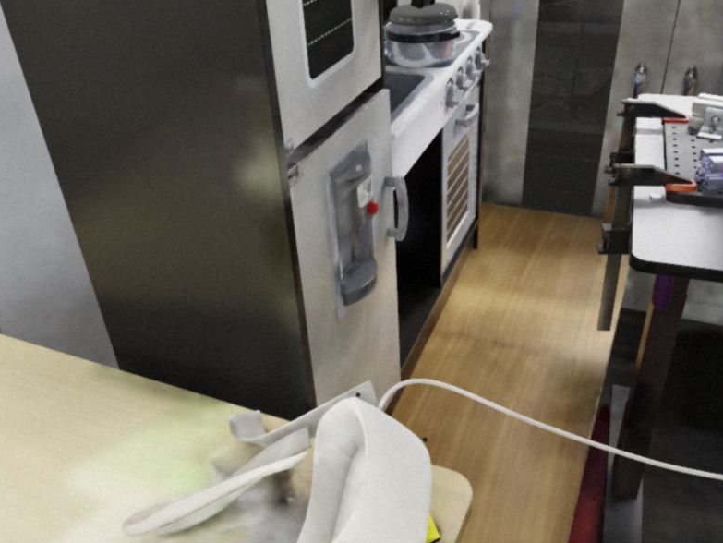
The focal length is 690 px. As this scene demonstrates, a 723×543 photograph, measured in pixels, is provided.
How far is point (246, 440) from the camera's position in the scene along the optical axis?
0.664 m

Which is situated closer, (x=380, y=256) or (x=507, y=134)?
(x=380, y=256)

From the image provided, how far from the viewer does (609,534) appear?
1286 millimetres

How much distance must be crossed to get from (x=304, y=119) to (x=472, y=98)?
0.788 meters

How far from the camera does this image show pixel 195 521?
0.615 meters

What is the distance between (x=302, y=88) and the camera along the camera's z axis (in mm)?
693

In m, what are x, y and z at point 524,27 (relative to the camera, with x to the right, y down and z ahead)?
(0.401, -0.602, 1.709)

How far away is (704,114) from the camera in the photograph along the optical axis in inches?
42.04

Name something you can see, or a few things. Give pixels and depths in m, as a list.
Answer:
- dark grey pot lid (440,17): 1.152 m

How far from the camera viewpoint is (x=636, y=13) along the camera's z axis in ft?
5.239

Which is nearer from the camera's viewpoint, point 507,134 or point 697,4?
point 697,4

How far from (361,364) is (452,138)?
21.61 inches

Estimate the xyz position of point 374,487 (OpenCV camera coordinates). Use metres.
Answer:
(0.010, 0.166, 0.528)

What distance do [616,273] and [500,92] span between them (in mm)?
959

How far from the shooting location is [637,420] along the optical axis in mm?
1248

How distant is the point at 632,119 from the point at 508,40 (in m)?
0.700

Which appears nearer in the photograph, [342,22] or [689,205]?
[342,22]

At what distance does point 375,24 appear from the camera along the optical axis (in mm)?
843
